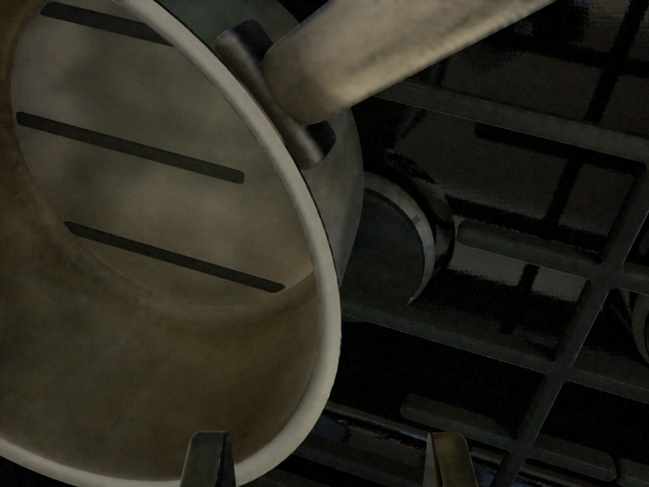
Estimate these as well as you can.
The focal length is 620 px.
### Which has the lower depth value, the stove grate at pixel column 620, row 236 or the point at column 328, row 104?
The point at column 328, row 104.

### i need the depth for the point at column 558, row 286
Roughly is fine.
13in.

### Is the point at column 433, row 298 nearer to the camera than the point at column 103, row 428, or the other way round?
The point at column 103, row 428.

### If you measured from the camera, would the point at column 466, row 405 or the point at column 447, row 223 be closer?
The point at column 447, row 223.

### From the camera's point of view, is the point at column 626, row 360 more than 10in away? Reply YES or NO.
YES.

